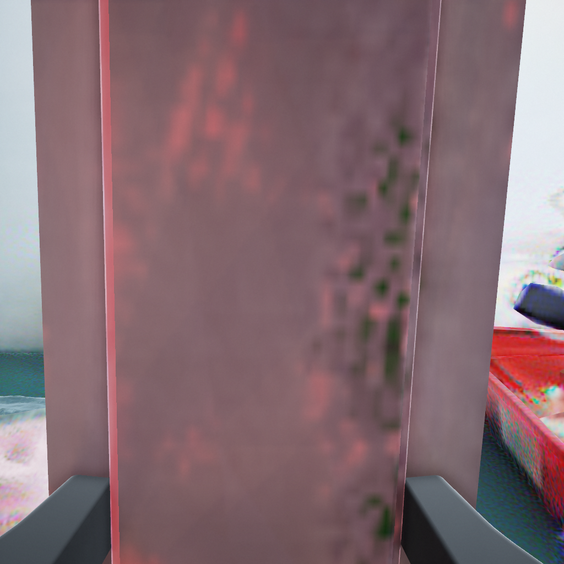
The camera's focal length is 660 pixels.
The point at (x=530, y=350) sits 78 centimeters from the camera.
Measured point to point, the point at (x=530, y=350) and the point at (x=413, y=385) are 75 centimeters apart.
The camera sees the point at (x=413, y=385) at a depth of 9 centimeters.
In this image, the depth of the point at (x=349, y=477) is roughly 8 centimeters.
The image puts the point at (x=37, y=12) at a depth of 8 centimeters.
